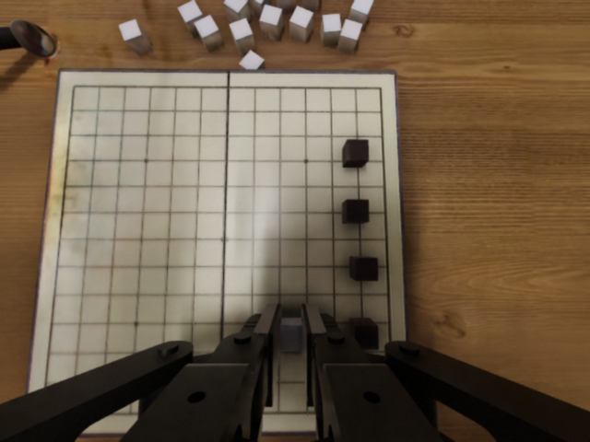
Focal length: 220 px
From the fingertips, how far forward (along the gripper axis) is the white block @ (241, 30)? about 16 mm
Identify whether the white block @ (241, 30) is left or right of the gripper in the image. left
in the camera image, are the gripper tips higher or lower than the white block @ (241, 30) lower
